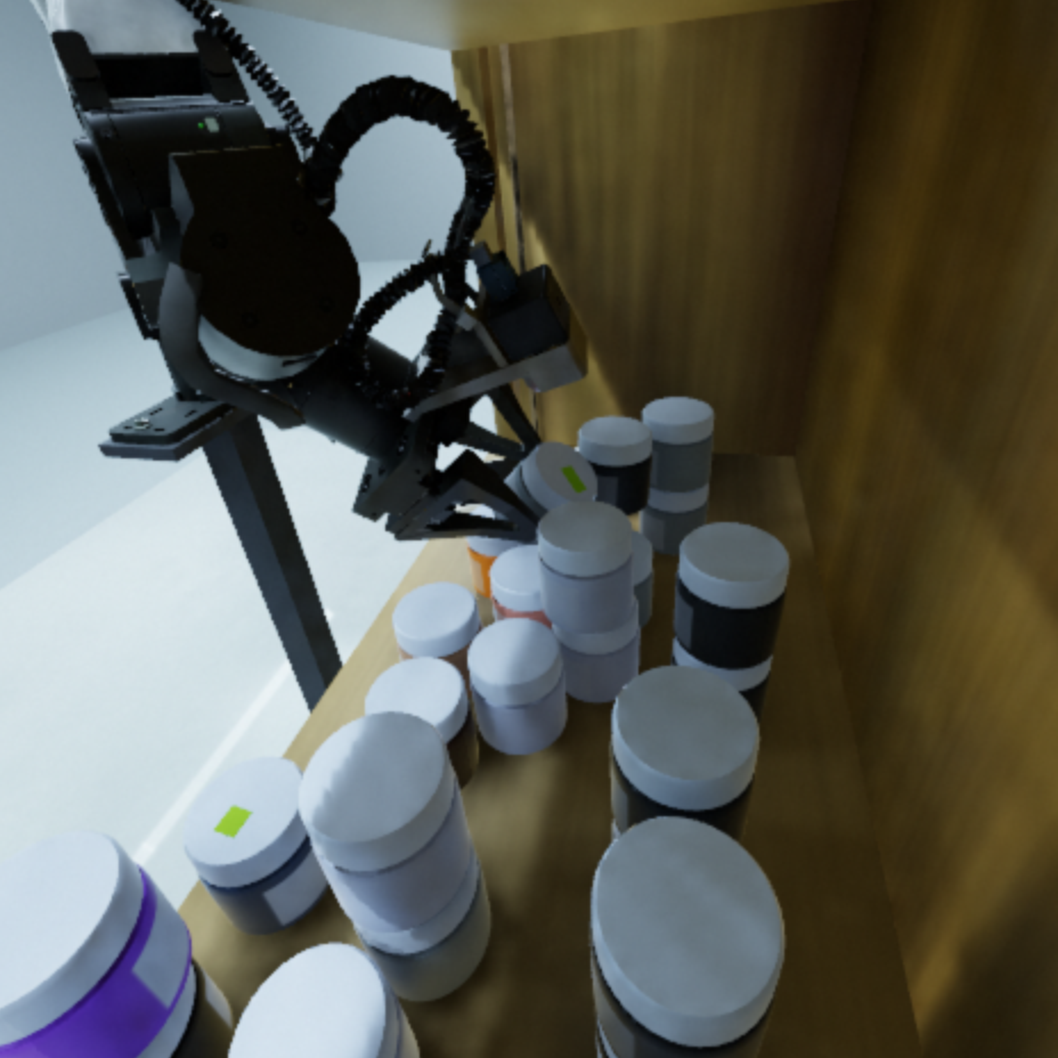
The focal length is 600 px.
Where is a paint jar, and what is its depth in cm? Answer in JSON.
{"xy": [609, 598], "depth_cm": 28.8}
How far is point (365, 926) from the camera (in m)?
0.193
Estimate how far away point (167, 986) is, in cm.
17.7
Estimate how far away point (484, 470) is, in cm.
30.2
